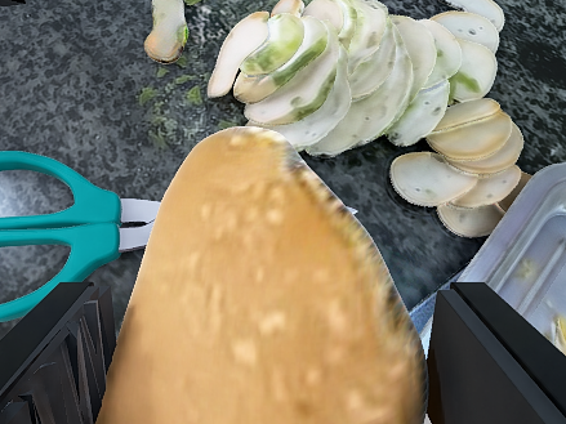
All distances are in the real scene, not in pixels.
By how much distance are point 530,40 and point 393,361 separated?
1.060ft

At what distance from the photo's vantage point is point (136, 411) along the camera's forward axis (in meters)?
0.070

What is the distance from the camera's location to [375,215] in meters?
0.245

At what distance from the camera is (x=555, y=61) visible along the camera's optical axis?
30.3cm

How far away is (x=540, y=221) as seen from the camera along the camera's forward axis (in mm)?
243

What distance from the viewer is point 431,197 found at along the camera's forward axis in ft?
0.786

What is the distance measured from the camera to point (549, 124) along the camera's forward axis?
282 mm

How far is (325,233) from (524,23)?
0.323m

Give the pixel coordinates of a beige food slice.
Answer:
[475,197]

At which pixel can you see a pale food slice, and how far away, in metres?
(418, 31), 0.266 metres

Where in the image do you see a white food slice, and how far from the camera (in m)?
(480, 0), 0.314 m

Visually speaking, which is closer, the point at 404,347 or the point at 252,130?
the point at 404,347

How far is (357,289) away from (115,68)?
9.97 inches

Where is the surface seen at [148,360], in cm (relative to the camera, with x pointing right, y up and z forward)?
(-2.4, -2.7, 7.4)

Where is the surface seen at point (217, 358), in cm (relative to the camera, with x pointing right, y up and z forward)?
(-1.1, -2.5, 6.9)

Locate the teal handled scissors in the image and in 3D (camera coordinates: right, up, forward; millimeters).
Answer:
(107,242), at (-91, -16, 211)

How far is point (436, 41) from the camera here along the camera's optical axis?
0.272 metres

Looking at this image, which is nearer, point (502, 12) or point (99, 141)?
point (99, 141)

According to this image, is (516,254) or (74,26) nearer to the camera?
(516,254)

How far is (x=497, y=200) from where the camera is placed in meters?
0.242

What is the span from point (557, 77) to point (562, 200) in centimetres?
10.4
